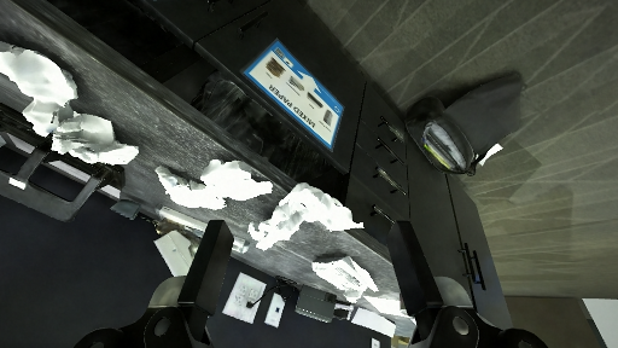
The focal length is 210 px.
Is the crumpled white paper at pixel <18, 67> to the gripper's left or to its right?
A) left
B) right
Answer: A
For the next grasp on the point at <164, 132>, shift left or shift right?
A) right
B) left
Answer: B
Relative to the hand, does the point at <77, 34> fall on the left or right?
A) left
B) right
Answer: A
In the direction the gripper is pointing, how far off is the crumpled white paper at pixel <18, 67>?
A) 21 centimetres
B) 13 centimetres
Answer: A
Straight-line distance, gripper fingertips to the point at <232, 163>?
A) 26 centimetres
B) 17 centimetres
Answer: A
